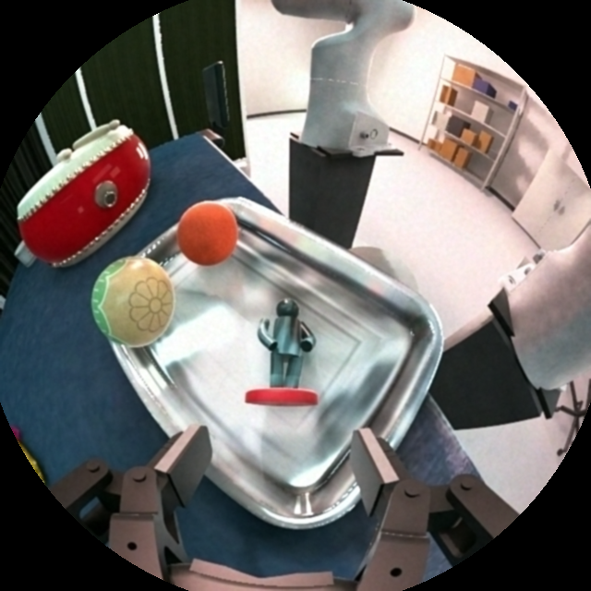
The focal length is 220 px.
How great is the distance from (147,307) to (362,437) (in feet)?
0.431

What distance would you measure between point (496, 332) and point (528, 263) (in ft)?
0.655

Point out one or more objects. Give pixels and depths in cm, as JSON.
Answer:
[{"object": "red drum", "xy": [114, 191], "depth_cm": 17.0}, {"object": "dark figurine", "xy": [283, 334], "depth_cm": 12.5}, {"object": "orange ball", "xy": [205, 240], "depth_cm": 14.4}]

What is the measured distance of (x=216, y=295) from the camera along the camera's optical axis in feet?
0.544

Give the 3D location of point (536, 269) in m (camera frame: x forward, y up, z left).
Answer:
(0.125, 0.028, -0.256)

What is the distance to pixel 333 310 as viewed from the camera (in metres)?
0.161

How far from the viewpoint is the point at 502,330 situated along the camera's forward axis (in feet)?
0.507

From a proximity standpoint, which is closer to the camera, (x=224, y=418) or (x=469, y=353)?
(x=224, y=418)

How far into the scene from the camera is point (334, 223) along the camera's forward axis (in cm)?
49.6

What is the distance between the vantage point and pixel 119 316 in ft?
0.316

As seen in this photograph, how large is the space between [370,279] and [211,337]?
0.421 feet

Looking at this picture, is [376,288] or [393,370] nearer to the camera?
[393,370]

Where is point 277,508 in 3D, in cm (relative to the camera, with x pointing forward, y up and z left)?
(7.7, -11.6, 1.0)

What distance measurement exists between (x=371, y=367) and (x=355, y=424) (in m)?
0.040

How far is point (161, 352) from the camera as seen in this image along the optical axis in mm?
138

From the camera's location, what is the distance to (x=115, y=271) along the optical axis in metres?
0.101

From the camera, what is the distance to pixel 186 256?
0.507 feet

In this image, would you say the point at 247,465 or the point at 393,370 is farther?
the point at 393,370
